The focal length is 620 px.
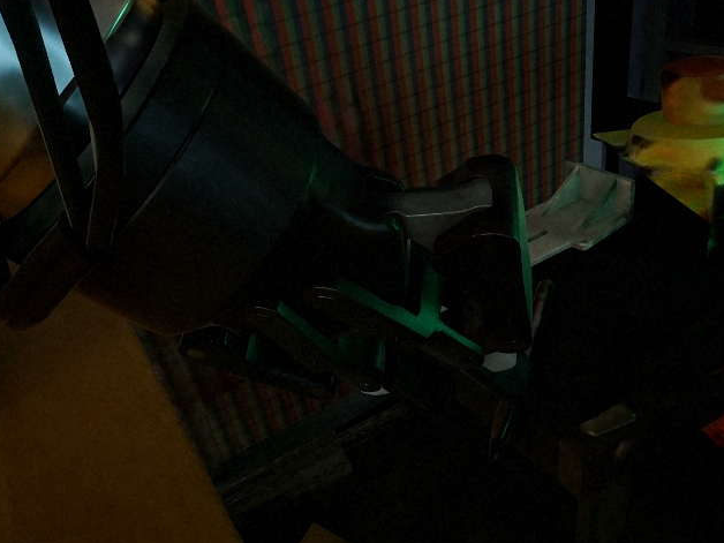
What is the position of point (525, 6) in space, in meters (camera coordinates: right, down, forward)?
(0.289, -0.471, 1.115)

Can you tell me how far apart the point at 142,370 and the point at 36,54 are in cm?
21.2

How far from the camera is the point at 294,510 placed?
4.082ft

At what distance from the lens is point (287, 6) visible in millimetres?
892

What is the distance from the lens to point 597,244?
392mm

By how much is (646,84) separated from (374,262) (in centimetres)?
184.3

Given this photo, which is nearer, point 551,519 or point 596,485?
point 596,485

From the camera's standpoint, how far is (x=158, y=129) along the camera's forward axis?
119mm

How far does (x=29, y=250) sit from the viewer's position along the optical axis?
126 millimetres

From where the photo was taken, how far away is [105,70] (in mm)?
72

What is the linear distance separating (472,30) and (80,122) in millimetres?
1065

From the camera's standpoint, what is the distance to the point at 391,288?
0.17m

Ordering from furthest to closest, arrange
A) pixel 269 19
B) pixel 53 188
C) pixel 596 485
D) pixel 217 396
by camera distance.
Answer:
pixel 217 396, pixel 269 19, pixel 596 485, pixel 53 188

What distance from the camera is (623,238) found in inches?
15.52

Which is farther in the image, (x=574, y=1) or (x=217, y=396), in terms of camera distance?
(x=574, y=1)

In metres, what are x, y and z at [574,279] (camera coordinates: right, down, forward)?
(0.123, 0.005, 0.366)

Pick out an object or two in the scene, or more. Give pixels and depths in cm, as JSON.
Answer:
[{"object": "white bracket", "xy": [593, 189], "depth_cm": 42.2}, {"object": "emergency stop button", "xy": [701, 130], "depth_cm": 34.6}]

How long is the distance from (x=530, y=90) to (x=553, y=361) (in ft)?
3.27
